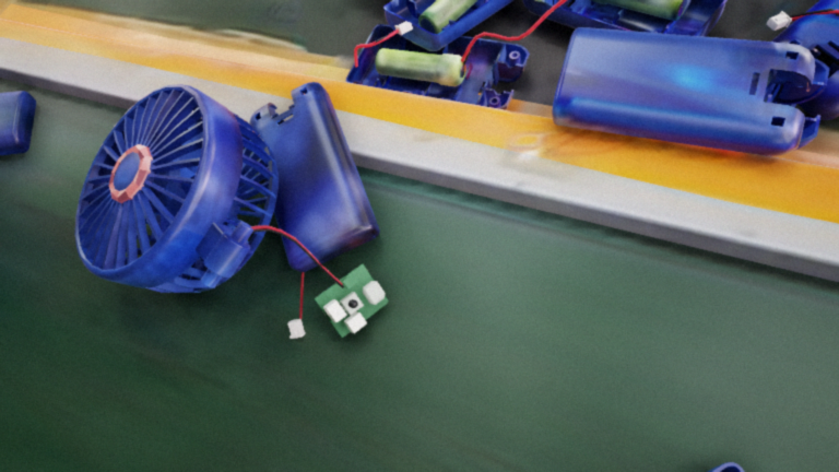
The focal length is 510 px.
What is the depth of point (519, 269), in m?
0.210
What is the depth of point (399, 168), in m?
0.236
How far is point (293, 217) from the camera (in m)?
0.226
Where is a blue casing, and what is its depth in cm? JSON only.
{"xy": [647, 97], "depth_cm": 19.8}
